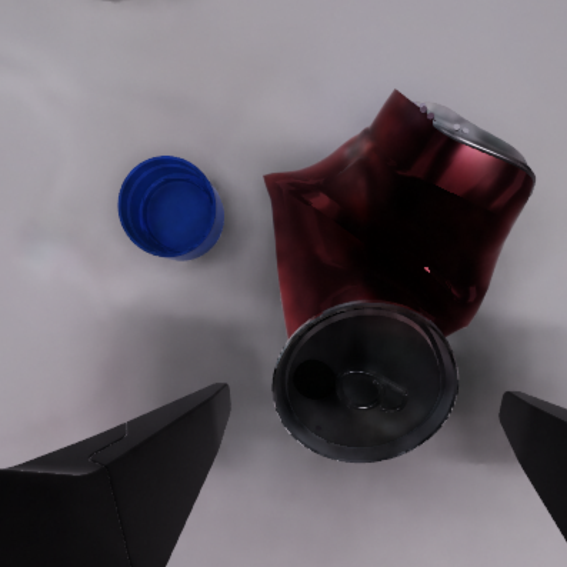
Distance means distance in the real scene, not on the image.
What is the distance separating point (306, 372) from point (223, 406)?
27 millimetres

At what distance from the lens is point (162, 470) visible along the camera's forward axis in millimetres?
68

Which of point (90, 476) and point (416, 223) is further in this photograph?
point (416, 223)

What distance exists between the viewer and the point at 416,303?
0.357 feet

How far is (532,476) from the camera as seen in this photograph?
7.3 cm

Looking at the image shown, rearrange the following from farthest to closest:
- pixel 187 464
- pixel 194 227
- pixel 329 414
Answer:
1. pixel 194 227
2. pixel 329 414
3. pixel 187 464

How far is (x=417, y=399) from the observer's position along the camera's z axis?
0.094 m

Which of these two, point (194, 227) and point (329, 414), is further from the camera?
point (194, 227)

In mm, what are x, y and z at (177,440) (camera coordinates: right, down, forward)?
(-23, 37, 74)

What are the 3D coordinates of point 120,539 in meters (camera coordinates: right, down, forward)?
(-0.029, 0.047, 0.056)

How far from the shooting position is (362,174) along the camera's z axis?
111 mm

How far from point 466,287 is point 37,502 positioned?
0.119m

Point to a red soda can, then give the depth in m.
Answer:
(386, 219), 0.110 m

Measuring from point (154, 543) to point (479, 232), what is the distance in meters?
0.117

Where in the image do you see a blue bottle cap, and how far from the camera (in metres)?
(153, 213), 0.157 metres

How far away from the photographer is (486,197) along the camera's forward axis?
0.092 m

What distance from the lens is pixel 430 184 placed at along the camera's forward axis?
0.317 feet

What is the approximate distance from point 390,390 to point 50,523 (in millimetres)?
83

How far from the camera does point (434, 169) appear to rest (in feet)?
0.313
